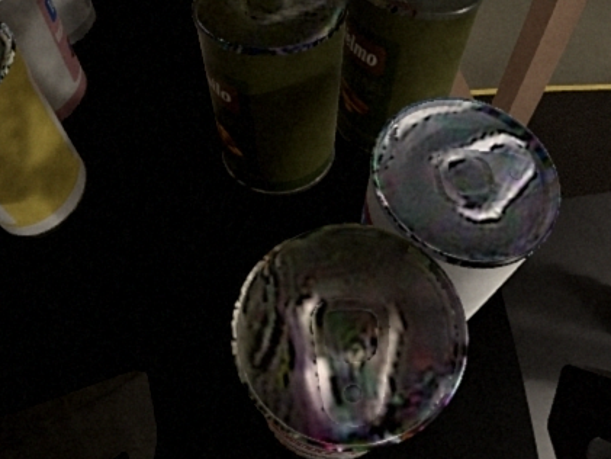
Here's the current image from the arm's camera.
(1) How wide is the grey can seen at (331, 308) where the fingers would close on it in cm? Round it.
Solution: Around 5 centimetres, I'd say.
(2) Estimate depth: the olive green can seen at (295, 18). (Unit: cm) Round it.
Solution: 16 centimetres or so.
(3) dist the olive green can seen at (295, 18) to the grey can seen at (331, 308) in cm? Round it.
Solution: Somewhere around 10 centimetres.
